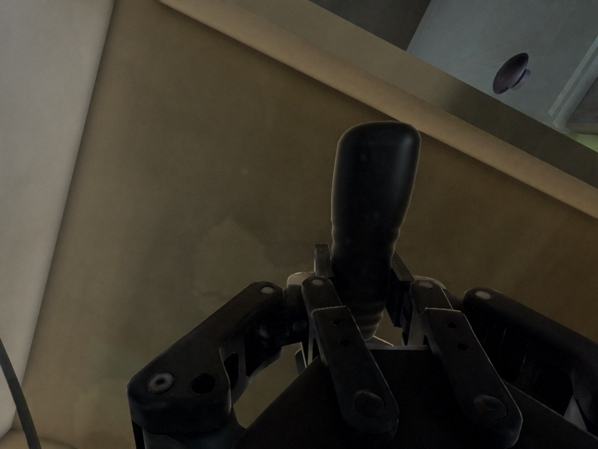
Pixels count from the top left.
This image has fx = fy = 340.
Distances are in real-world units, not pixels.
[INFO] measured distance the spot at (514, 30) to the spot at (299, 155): 279 mm.
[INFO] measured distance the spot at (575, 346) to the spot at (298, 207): 150 mm.
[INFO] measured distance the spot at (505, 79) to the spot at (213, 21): 227 mm.
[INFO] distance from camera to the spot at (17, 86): 144 mm.
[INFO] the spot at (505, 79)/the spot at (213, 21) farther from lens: The spot at (505, 79).
